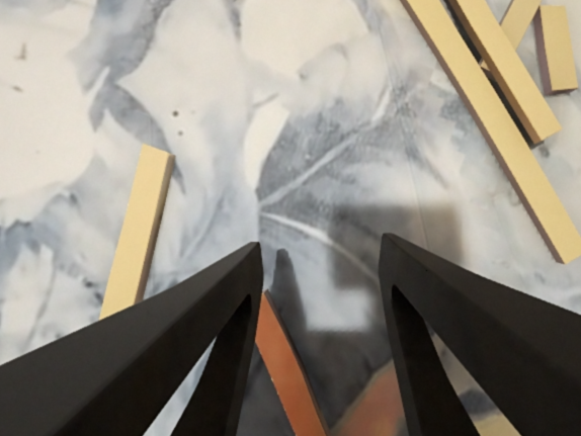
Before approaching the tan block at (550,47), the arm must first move three inches right and two inches up.
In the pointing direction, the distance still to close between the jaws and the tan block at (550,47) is two inches.
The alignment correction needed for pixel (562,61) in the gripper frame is four inches right and two inches up.
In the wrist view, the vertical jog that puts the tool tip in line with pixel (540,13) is three inches up.
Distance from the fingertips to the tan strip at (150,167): three inches.
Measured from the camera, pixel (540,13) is four inches away.
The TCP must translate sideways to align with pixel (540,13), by three inches right.
